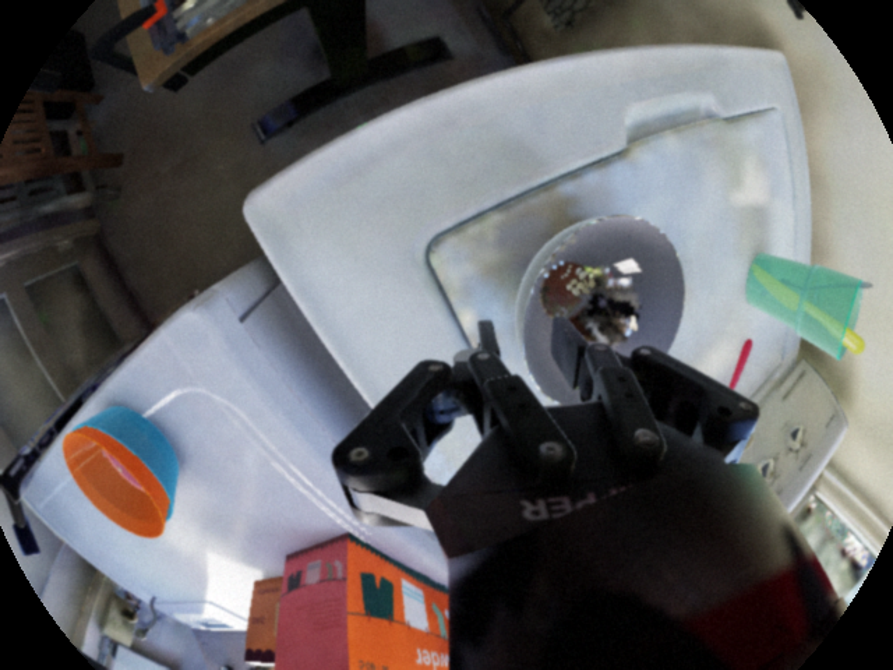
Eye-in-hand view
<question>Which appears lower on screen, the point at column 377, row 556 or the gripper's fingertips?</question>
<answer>the point at column 377, row 556</answer>
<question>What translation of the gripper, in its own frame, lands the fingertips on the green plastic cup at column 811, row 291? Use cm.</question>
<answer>right by 31.6, up by 3.4, forward by 3.0</answer>
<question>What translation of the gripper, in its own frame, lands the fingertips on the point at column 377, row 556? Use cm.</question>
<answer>left by 11.5, down by 27.9, forward by 2.6</answer>
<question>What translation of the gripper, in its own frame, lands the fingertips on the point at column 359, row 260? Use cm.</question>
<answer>left by 9.2, up by 3.1, forward by 4.4</answer>
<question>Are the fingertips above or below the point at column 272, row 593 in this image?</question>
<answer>above</answer>
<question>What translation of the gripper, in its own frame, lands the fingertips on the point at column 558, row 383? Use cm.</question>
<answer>right by 3.6, down by 4.7, forward by 2.7</answer>
